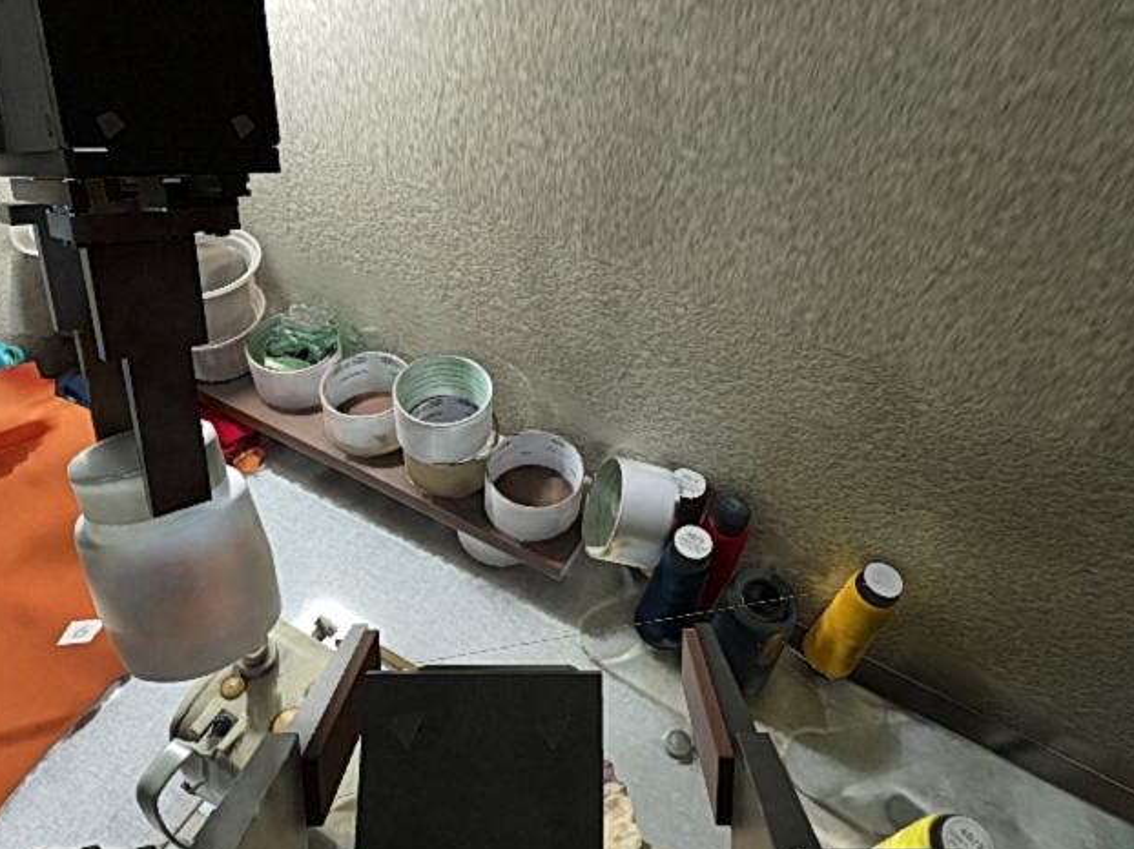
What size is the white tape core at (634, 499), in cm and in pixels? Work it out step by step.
Actual size ≈ 8.0 cm
Edge pixels: (619, 562), (644, 463)
Size in the image = √((644 - 619)² + (562 - 463)²) = 102 px
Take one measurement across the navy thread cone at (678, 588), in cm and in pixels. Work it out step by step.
Actual size ≈ 4.3 cm
Edge pixels: (650, 575), (701, 599)
Size in the image = √((701 - 650)² + (599 - 575)²) = 56 px
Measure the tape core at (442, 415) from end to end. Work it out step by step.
Actual size ≈ 9.2 cm
Edge pixels: (442, 355), (442, 462)
Size in the image = 462 - 355 = 107 px
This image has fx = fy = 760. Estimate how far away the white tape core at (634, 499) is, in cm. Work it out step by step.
Depth = focal length · actual size / size in the image = 760 · 8.0 / 102 = 59.6 cm
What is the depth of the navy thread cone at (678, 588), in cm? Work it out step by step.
Depth = focal length · actual size / size in the image = 760 · 4.3 / 56 = 58.4 cm
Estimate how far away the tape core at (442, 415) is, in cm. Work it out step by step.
Depth = focal length · actual size / size in the image = 760 · 9.2 / 107 = 65.3 cm
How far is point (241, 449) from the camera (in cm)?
72.7
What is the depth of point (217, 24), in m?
0.164
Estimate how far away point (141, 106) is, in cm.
15.7
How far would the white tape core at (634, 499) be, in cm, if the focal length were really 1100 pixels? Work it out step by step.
Depth = focal length · actual size / size in the image = 1100 · 8.0 / 102 = 86.3 cm
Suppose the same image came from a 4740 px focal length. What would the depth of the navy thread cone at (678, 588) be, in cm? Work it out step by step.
Depth = focal length · actual size / size in the image = 4740 · 4.3 / 56 = 364.0 cm
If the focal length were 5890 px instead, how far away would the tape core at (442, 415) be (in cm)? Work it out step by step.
Depth = focal length · actual size / size in the image = 5890 · 9.2 / 107 = 506.4 cm
